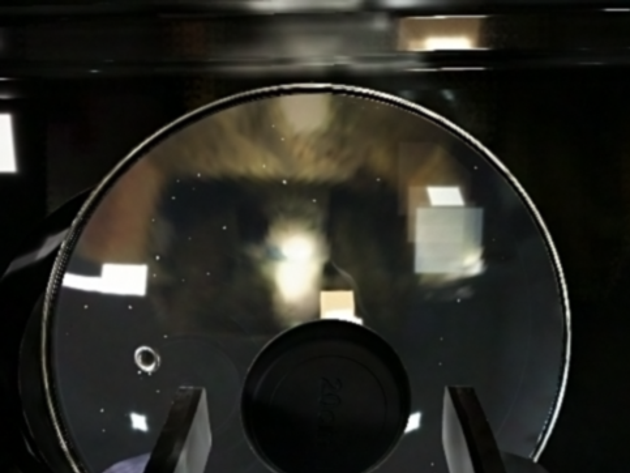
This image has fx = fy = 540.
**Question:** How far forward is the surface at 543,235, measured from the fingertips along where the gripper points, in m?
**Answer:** about 0.062 metres

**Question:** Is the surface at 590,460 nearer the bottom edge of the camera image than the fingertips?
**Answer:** yes

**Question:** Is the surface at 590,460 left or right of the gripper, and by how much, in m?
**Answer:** right: 0.123 metres

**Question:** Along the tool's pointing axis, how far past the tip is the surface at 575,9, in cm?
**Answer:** about 9.9 centimetres

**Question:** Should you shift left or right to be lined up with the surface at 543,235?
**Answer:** right

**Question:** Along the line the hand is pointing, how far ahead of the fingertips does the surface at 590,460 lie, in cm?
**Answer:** about 6.7 centimetres

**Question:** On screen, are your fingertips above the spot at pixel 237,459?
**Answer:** yes

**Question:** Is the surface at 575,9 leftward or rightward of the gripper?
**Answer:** right

